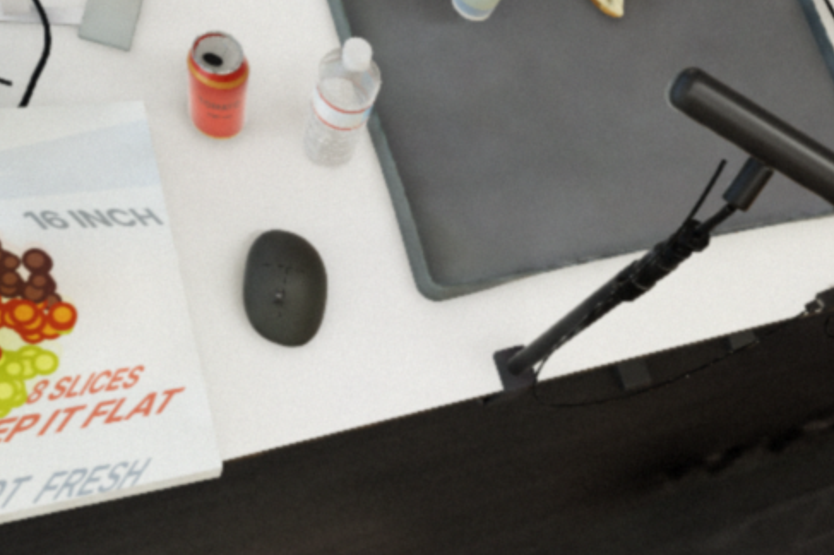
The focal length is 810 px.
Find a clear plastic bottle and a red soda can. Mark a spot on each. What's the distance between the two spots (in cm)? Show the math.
Clear plastic bottle: pixel (333, 127), depth ≈ 91.8 cm
Red soda can: pixel (209, 62), depth ≈ 86.6 cm
Gap across the image ≈ 13.5 cm
Depth gap = 91.8 − 86.6 = 5.2 cm
Distance = √(gap across the image² + depth gap²) = √(13.5² + 5.2²) = 14.5 cm
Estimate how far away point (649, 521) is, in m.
1.86
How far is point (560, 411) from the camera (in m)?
1.86
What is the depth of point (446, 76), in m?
1.09
